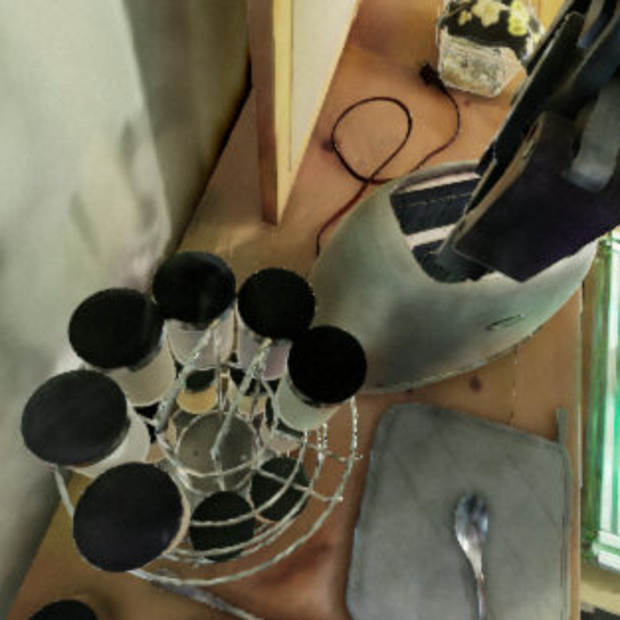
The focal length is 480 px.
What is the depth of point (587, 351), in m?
0.745
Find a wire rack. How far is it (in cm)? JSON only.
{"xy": [203, 448], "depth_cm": 44.6}
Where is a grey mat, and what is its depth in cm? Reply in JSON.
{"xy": [411, 603], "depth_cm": 42.0}
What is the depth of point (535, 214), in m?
0.123
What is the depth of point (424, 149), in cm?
66.9
